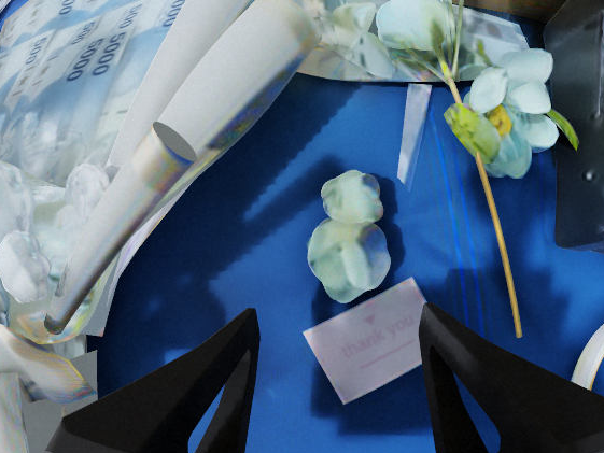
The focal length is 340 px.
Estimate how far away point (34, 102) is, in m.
0.146
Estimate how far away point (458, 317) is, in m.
0.153
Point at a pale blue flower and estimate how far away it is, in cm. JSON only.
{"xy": [493, 101], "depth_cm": 14.1}
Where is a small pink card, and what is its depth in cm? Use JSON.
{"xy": [370, 361], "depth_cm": 14.7}
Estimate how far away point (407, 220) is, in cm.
16.4
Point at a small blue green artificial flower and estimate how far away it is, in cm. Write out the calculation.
Location: (341, 267)
Endpoints: (337, 176), (355, 299)
Apparent span = sqrt((355 - 337)^2 + (299 - 176)^2) = 124 px
Real span ≈ 5.3 cm
Distance from the camera = focal length * real span / apparent span = 340 * 5.3 / 124 = 14.5 cm
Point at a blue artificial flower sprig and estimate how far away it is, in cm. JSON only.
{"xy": [418, 5], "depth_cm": 14.1}
